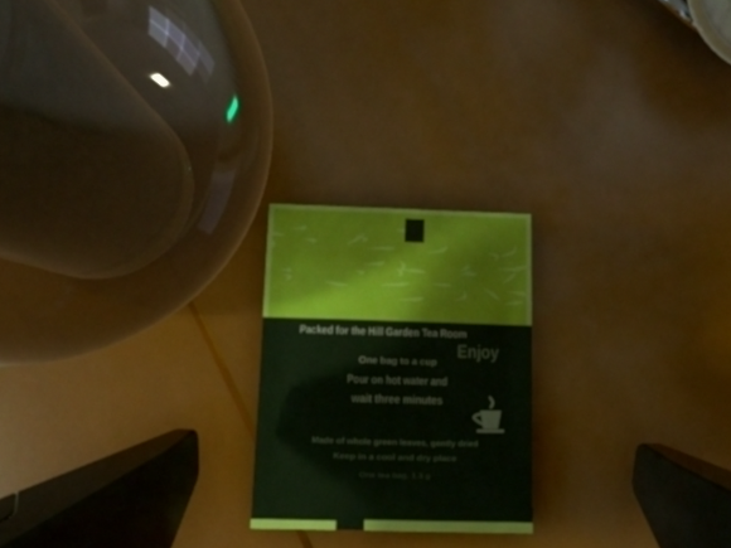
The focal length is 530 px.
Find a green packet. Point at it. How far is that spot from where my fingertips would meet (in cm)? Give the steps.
Where the fingertips would meet: pixel (417, 462), depth ~ 10.5 cm
Green packet: pixel (392, 328), depth ~ 12.4 cm
Forward = object depth - fingertip depth = 12.4 - 10.5 = 1.9 cm
Right of the fingertips ~ -0.5 cm
Down from the fingertips ~ -2.5 cm
Straight-line distance = sqrt(forward**2 + right**2 + down**2) = sqrt(1.9**2 + (-0.5)**2 + (-2.5)**2) = 3.2 cm
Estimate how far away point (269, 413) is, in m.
0.12
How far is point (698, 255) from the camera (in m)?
0.14
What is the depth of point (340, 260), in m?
0.13
